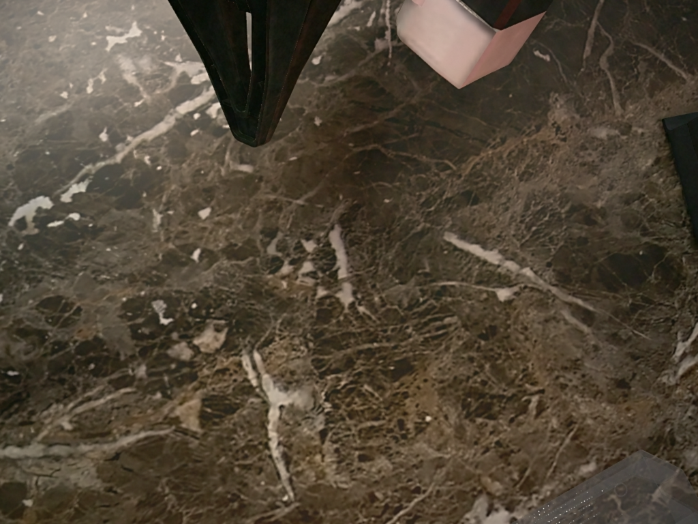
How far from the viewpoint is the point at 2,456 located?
12.84 inches

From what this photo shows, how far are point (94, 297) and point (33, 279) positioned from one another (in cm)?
2.8

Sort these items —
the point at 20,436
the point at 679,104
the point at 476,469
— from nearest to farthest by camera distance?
1. the point at 20,436
2. the point at 476,469
3. the point at 679,104

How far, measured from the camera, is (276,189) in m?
0.355

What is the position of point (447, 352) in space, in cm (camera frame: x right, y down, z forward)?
(4.8, 4.4, 35.6)

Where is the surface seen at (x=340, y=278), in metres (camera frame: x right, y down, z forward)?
(-0.004, 0.008, 0.354)

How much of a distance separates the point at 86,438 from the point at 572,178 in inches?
10.49

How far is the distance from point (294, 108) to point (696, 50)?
218 mm

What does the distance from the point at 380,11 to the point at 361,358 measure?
175 mm

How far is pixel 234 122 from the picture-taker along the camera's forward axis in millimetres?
292

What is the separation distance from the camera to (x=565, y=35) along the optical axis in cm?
38.3

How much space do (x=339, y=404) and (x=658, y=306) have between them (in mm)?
170

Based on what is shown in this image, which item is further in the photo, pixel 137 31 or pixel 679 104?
pixel 679 104

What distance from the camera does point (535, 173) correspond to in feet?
1.222

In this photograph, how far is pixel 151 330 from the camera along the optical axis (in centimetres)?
34.0

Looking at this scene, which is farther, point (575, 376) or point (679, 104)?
point (679, 104)

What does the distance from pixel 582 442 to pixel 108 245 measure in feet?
0.808

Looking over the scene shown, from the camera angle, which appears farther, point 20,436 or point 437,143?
point 437,143

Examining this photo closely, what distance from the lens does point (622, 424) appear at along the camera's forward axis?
1.189 feet

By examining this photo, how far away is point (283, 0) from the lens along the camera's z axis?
234mm

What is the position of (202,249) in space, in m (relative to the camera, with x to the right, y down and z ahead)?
(-0.070, -0.006, 0.348)

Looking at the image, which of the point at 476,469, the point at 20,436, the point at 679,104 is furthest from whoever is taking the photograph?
the point at 679,104

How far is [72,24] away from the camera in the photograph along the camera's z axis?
1.157ft
